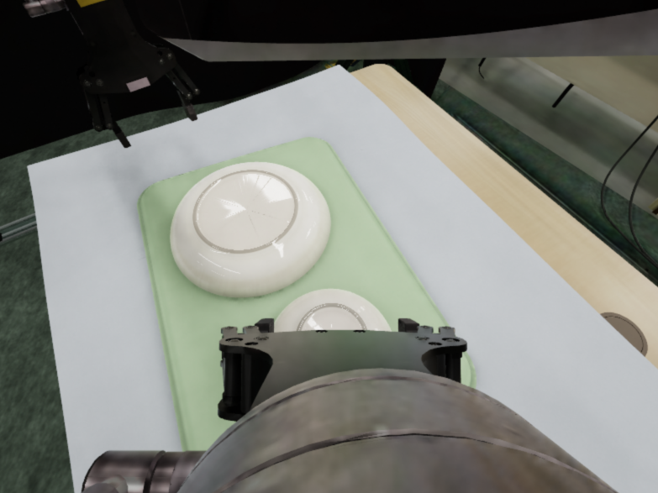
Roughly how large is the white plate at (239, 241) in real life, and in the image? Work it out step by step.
Actual size ≈ 17.0 cm
Edges: (171, 249), (328, 210)
Apparent size = √((328 - 171)² + (249 - 210)²) = 162 px
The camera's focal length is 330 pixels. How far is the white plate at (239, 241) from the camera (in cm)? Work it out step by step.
Depth = focal length · actual size / apparent size = 330 · 17.0 / 162 = 34.6 cm
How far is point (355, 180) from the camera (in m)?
0.432
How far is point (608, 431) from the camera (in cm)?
28.2
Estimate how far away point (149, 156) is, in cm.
45.8
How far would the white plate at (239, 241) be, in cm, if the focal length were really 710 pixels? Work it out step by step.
Depth = focal length · actual size / apparent size = 710 · 17.0 / 162 = 74.5 cm
